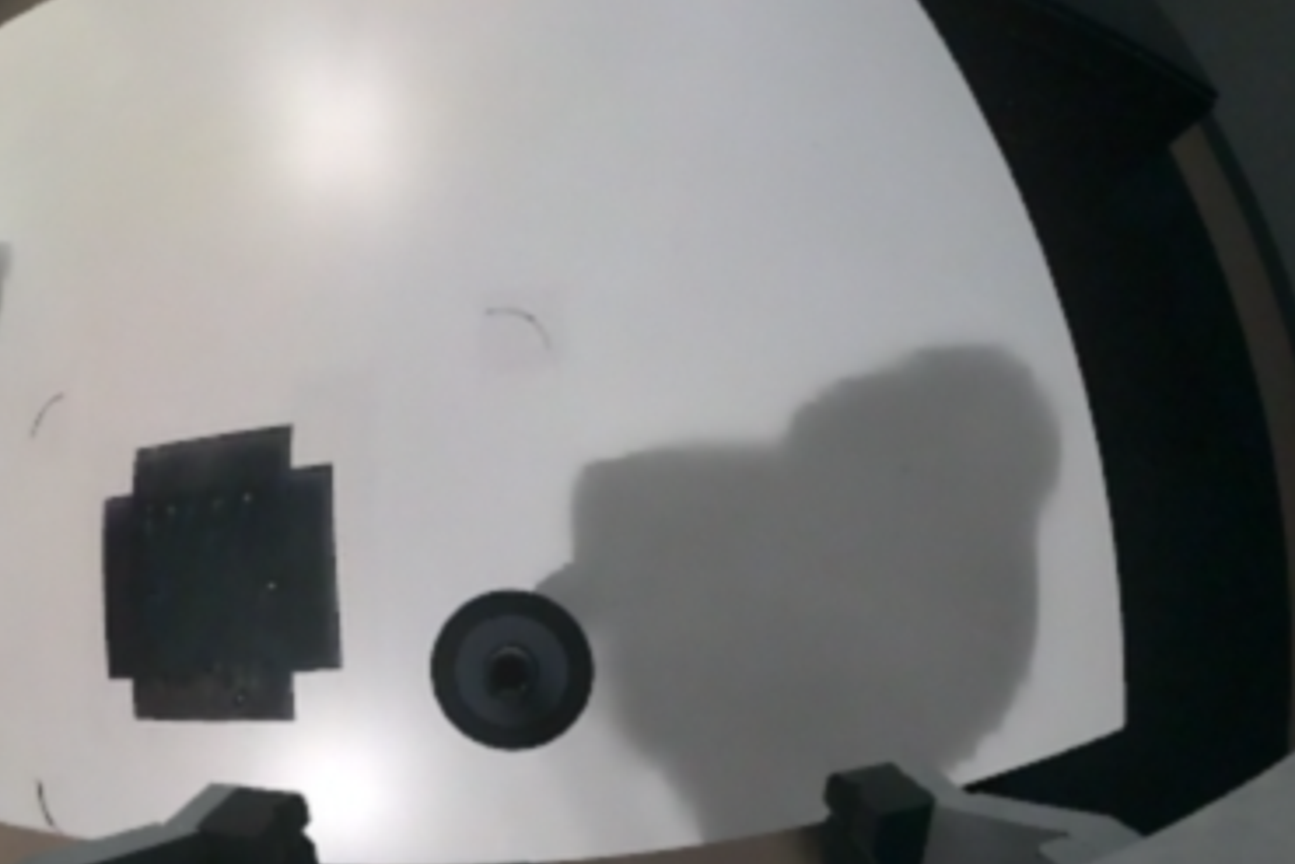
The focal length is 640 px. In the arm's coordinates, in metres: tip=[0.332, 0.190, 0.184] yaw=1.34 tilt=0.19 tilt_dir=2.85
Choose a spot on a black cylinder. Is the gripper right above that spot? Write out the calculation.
Black cylinder: at (512, 669)
Where the gripper would land: (554, 684)
Offset right in the picture ≈ -0.009 m
Offset up in the picture ≈ 0.022 m
Picture right, in the arm's axes = (cos(yaw), sin(yaw)) = (cos(1.34), sin(1.34)) = (0.229, 0.973)
Picture up, in the arm's axes = (-sin(yaw), cos(yaw)) = (-0.973, 0.229)
Move = offset right · picture right + offset up · picture up = -0.009 · (0.229, 0.973) + 0.022 · (-0.973, 0.229) = (-0.023, -0.004) m
New position = tip + move = (0.332, 0.190) + (-0.023, -0.004) = (0.309, 0.186) m
Length of the move = √((-0.023)² + (-0.004)²) = 0.023 m
Lined up (within 0.02 m)? 0.023 ≥ 0.02, so no
